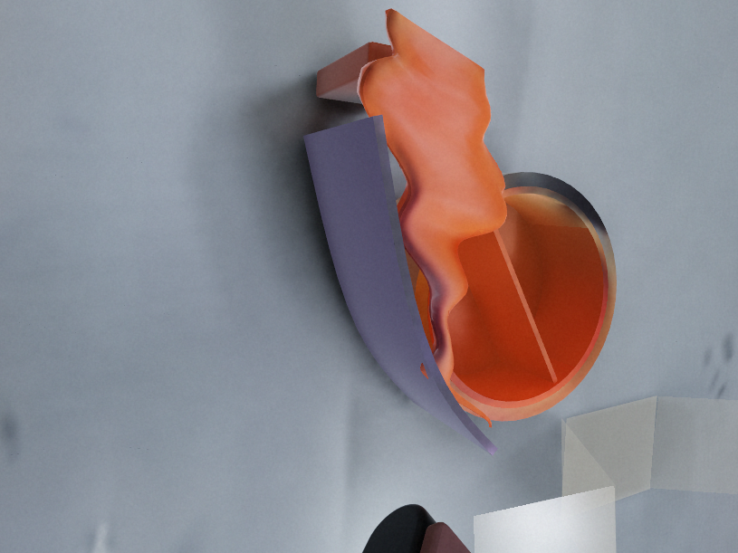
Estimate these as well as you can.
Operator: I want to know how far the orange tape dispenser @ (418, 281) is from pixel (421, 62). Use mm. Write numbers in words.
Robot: Sixty-eight millimetres.
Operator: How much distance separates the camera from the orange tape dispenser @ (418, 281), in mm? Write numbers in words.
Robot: One hundred ninety-two millimetres.
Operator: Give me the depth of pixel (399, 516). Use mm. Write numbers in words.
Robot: One hundred twenty-one millimetres.
